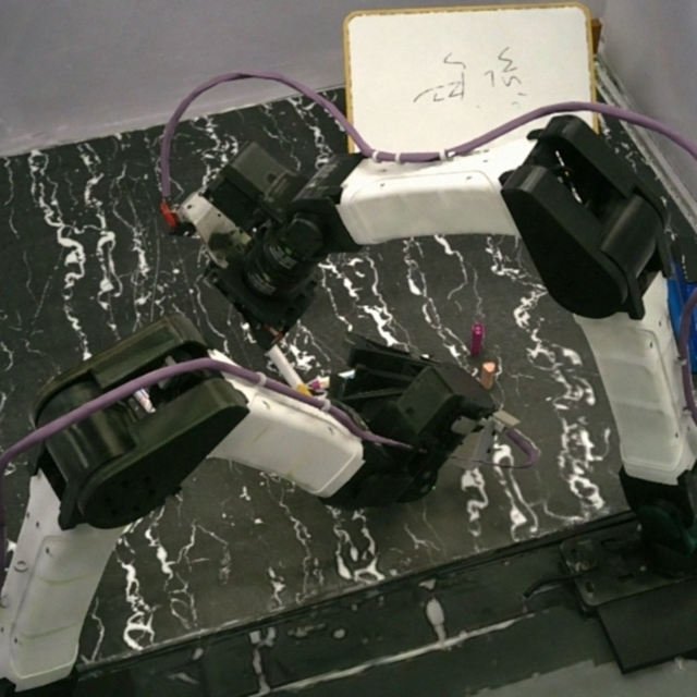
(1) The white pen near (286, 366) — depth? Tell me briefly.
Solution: 127 cm, roughly.
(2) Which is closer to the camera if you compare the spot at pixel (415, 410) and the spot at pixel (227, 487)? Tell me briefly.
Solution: Closer: the spot at pixel (415, 410)
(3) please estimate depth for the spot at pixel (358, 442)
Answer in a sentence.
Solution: The spot at pixel (358, 442) sits about 93 cm away.
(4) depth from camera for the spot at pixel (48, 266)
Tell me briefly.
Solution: About 138 cm from the camera.
